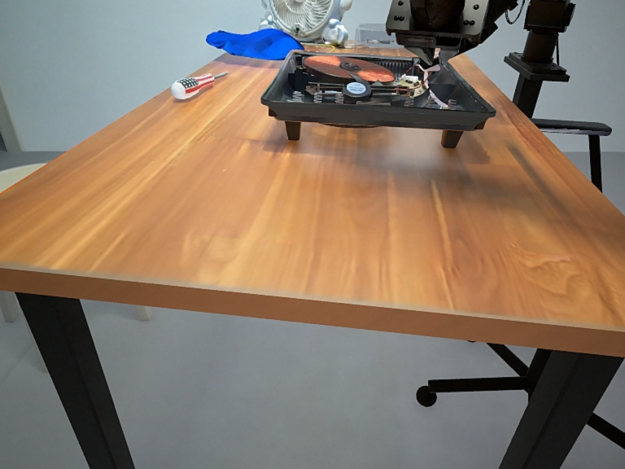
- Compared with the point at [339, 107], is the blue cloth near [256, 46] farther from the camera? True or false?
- true
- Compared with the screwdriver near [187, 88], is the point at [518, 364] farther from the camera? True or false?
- true
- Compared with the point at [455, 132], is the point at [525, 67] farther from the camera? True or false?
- true
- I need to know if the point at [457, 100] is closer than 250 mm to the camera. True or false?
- false
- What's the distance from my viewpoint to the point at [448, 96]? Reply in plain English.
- That's 653 mm.
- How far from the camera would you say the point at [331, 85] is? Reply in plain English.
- The point at [331, 85] sits about 601 mm away.
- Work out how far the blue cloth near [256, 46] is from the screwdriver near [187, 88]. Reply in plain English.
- Roughly 323 mm.
